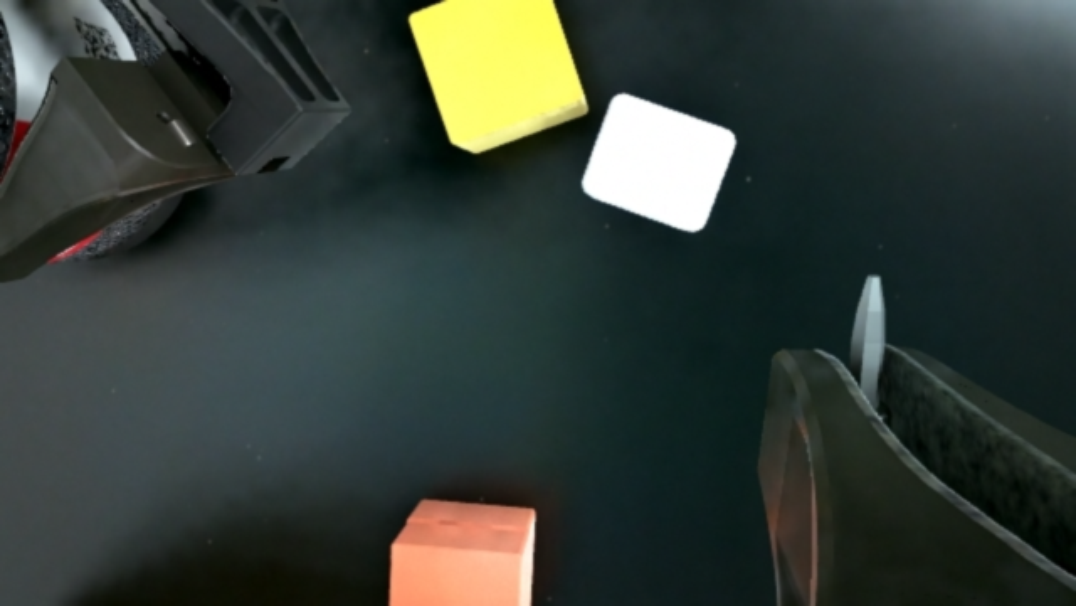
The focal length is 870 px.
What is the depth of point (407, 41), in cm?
24.8
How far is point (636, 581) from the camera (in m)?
0.258
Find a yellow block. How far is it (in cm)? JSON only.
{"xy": [516, 90], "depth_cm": 21.6}
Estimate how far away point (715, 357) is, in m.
0.249
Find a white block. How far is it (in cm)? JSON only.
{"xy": [636, 164], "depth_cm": 21.5}
